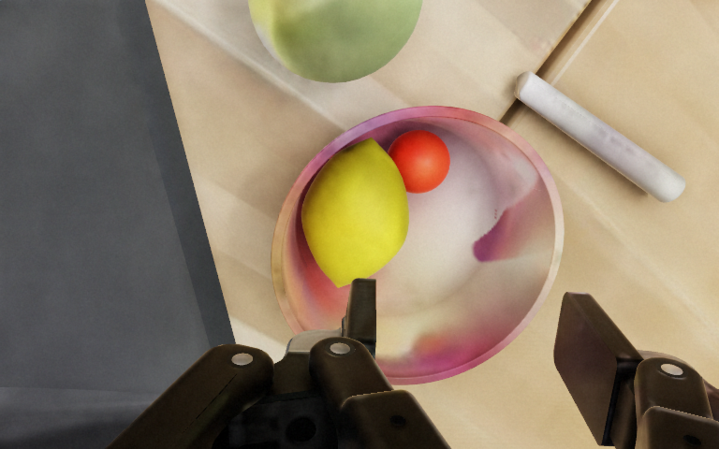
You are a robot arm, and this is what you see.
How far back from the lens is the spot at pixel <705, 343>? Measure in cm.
about 35.3 cm

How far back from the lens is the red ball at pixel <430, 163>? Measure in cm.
about 25.5 cm

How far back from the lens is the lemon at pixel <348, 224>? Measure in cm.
about 24.5 cm

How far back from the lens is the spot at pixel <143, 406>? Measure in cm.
about 30.1 cm

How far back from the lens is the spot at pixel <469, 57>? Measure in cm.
about 27.5 cm

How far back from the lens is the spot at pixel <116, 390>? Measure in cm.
about 29.8 cm

